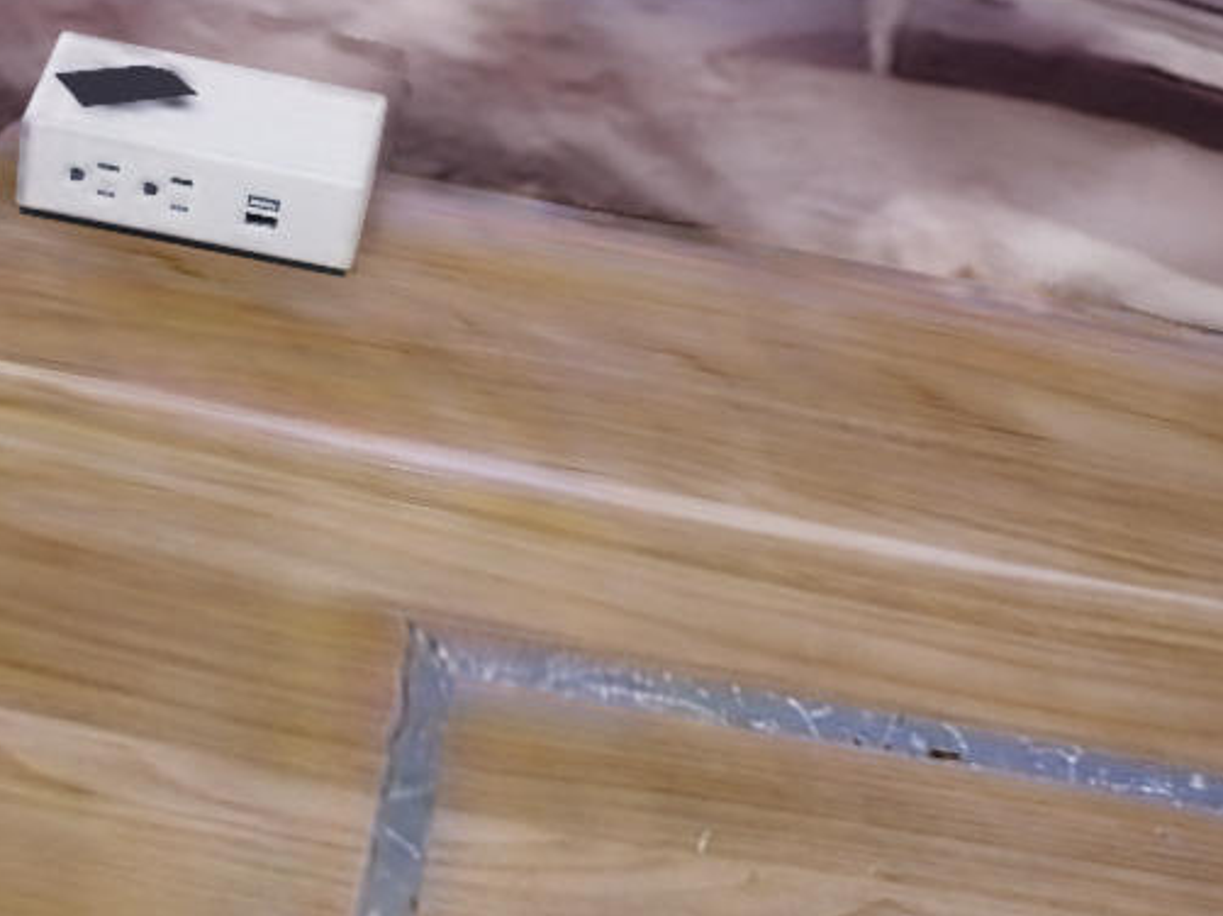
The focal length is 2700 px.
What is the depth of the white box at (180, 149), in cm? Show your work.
True size: about 14.1 cm
Edges: (22, 118), (370, 188)
Size in pixels = sqrt((370 - 22)^2 + (188 - 118)^2) = 355 px
Depth = focal length * true size / size in pixels = 2700 * 14.1 / 355 = 107.2 cm
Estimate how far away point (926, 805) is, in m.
0.93
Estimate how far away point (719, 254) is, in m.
1.17
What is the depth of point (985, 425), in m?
1.10
